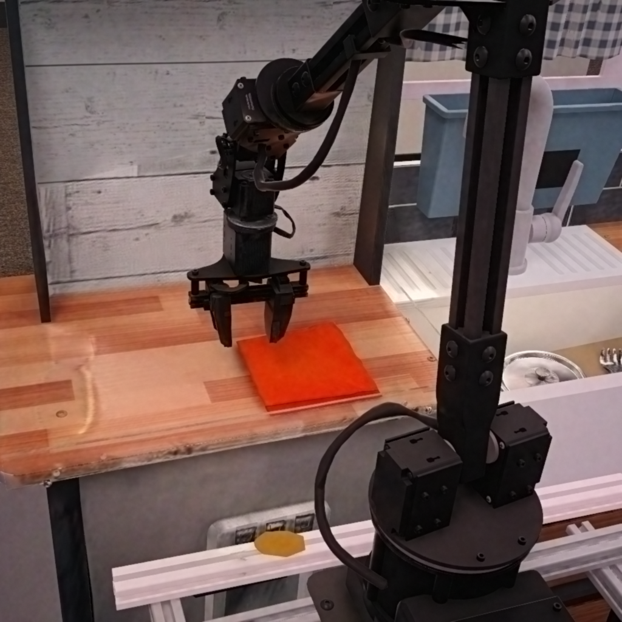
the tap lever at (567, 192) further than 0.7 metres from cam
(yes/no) yes
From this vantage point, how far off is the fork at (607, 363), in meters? approximately 0.968 metres
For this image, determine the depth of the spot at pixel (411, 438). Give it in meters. approximately 0.456 metres
